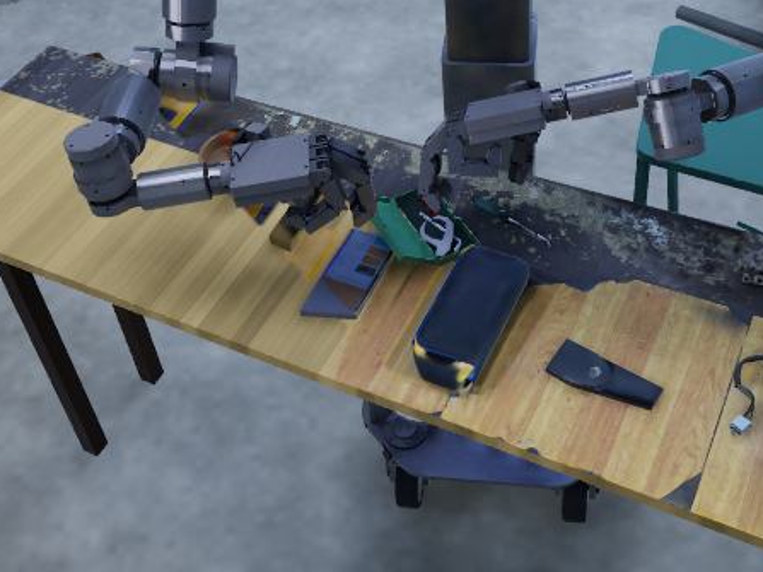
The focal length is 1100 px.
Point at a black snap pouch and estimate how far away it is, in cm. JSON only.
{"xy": [579, 366], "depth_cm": 140.8}
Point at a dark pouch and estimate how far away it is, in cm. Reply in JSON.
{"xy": [482, 318], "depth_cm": 142.5}
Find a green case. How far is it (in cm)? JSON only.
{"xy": [395, 214], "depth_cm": 163.9}
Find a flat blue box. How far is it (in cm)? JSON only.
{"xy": [342, 277], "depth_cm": 155.5}
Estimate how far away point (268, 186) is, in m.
1.374
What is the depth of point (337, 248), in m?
1.614
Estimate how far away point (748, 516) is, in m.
1.250
